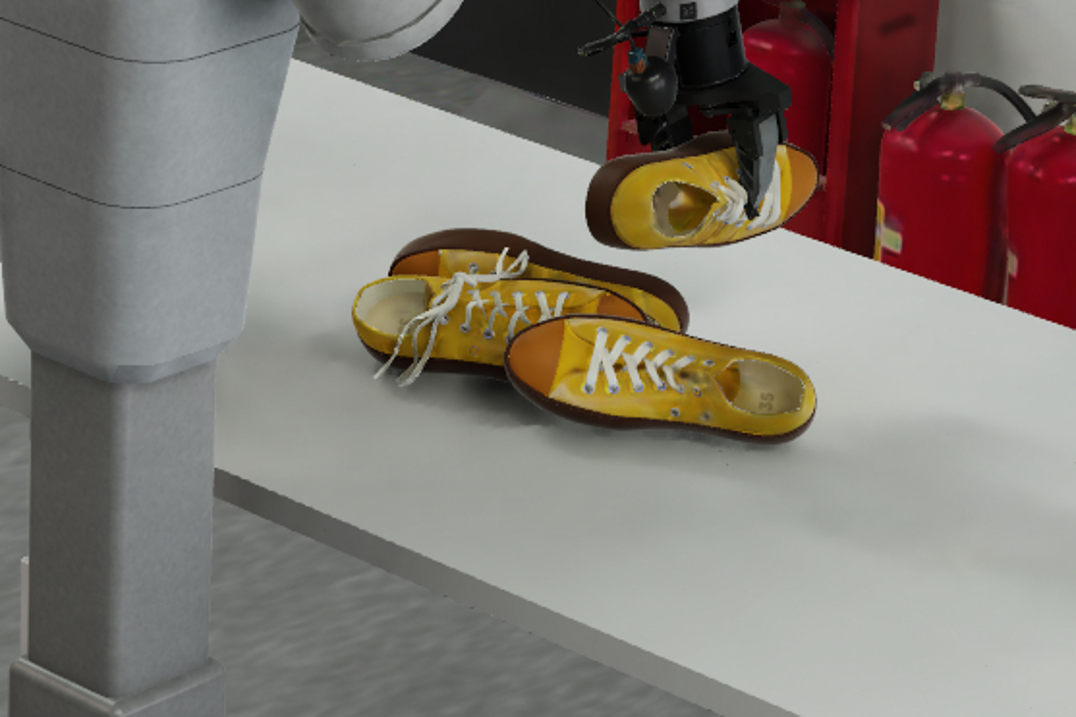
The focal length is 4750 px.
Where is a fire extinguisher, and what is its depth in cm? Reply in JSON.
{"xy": [1071, 252], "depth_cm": 526.9}
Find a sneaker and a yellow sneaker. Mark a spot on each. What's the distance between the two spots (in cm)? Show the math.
Sneaker: pixel (667, 186), depth ≈ 356.8 cm
Yellow sneaker: pixel (767, 402), depth ≈ 357.1 cm
Difference across the image ≈ 17.9 cm
Depth difference = 357.1 − 356.8 = 0.3 cm
Distance = √(difference across the image² + depth difference²) = √(17.9² + 0.3²) = 17.9 cm
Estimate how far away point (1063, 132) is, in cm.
528.5
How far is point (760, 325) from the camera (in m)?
3.802
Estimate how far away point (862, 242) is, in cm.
547.9
